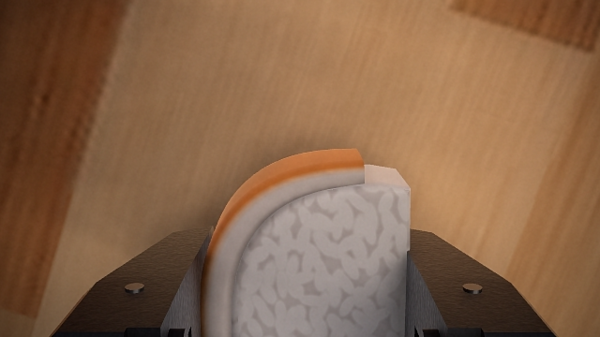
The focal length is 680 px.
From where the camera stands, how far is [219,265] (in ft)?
0.363

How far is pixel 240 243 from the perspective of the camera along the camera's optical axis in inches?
4.34

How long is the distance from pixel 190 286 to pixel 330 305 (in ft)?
0.079

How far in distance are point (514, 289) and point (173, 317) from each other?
0.152 feet

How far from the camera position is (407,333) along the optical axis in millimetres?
111

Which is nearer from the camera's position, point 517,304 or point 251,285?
point 517,304

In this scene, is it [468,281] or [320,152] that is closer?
[468,281]

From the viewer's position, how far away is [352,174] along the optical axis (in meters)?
0.110

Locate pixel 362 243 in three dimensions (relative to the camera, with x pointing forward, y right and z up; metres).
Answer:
(0.111, 0.010, -0.012)

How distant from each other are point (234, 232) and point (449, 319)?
0.132 feet

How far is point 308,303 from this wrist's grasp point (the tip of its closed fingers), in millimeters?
18

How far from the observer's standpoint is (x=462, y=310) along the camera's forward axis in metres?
0.086

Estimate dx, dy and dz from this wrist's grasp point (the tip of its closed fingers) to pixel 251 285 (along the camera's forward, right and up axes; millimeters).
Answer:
(-18, -9, 4)

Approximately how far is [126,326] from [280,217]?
0.116 ft

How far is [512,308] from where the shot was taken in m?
0.086

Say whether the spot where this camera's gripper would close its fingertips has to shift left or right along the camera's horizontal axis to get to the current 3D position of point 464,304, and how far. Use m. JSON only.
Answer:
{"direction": "right", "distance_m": 0.021}

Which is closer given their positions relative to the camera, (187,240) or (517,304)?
(517,304)

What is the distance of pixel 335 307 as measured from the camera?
0.370ft

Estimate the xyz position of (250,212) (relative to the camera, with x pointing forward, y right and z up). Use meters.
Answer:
(0.109, -0.008, -0.007)

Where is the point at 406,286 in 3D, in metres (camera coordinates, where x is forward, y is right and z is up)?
(0.112, 0.018, -0.020)

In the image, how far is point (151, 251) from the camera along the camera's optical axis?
11.1 centimetres

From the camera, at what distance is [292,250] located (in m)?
0.111

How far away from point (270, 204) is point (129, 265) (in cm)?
2.4
